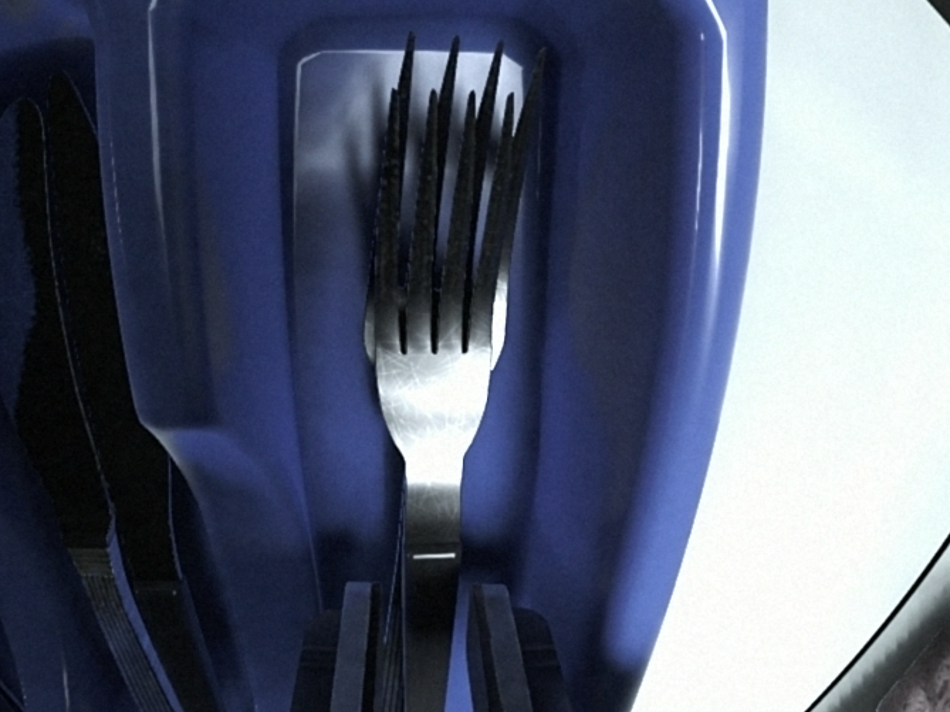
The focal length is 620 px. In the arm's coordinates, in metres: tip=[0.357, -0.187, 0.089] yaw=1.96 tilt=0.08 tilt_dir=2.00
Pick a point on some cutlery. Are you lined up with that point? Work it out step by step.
Cutlery: pixel (433, 407)
Spot straight below the gripper: (424, 599)
Gap right in the image: about 0.003 m
Gap up in the image: about 0.041 m
Image right, in the arm's axes = (cos(yaw), sin(yaw)) = (cos(1.96), sin(1.96)) = (-0.379, 0.925)
Image up, in the arm's axes = (-sin(yaw), cos(yaw)) = (-0.925, -0.379)
Move = gap right * image right + gap up * image up = 0.003 * (-0.379, 0.925) + 0.041 * (-0.925, -0.379) = (-0.039, -0.013) m
New position = tip + move = (0.357, -0.187) + (-0.039, -0.013) = (0.318, -0.200) m
Length of the move = sqrt((-0.039)^2 + (-0.013)^2) = 0.041 m
Lined up (within 0.02 m)? 0.041 >= 0.02, so no
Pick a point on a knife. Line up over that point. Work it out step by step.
Knife: pixel (33, 376)
Spot straight below the gripper: (424, 599)
Gap right in the image: about -0.076 m
Gap up in the image: about 0.049 m
Image right, in the arm's axes = (cos(yaw), sin(yaw)) = (cos(1.96), sin(1.96)) = (-0.379, 0.925)
Image up, in the arm's axes = (-sin(yaw), cos(yaw)) = (-0.925, -0.379)
Move = gap right * image right + gap up * image up = -0.076 * (-0.379, 0.925) + 0.049 * (-0.925, -0.379) = (-0.017, -0.089) m
New position = tip + move = (0.357, -0.187) + (-0.017, -0.089) = (0.340, -0.276) m
Length of the move = sqrt((-0.017)^2 + (-0.089)^2) = 0.091 m
Lined up already (within 0.02 m)? 0.091 >= 0.02, so no
